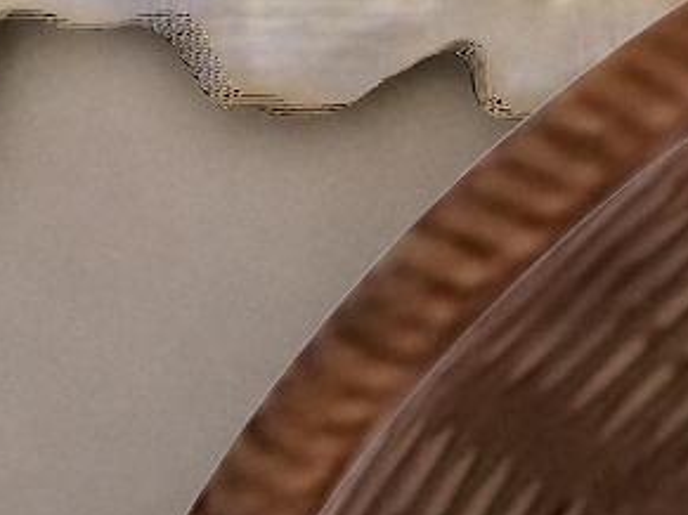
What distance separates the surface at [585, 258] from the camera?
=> 0.178m
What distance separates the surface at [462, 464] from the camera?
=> 0.188m
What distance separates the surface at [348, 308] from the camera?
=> 0.142m
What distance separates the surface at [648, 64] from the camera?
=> 0.138m
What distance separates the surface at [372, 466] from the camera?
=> 0.175m
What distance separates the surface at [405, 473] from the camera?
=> 0.183m
